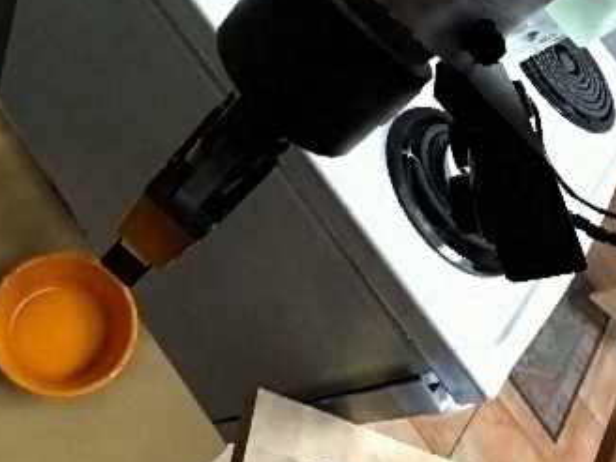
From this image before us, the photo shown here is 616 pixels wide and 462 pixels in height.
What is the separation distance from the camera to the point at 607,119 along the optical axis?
855mm

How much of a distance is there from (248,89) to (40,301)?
7.30 inches

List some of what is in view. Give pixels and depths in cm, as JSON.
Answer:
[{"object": "small orange dish", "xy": [61, 305], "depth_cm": 29.2}, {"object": "large coil stove burner", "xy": [551, 61], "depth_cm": 81.1}]

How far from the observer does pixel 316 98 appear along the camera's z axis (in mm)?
185

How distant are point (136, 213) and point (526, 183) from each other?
0.430 ft

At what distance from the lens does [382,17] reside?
17.3 centimetres

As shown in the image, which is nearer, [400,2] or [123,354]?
[400,2]

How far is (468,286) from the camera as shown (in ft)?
1.697

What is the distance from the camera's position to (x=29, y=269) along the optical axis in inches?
10.62

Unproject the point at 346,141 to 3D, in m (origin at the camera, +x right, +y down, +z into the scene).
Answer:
(0.013, -0.034, 0.205)

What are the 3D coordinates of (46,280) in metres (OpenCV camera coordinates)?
(-0.148, 0.028, 0.288)

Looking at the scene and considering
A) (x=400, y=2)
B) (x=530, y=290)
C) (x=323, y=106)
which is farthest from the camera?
(x=530, y=290)

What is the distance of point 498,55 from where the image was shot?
0.549ft

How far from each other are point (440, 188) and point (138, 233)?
0.376 meters

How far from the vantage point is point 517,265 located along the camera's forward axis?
0.585ft

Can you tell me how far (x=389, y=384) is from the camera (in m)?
0.535

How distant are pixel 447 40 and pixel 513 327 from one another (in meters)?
0.408
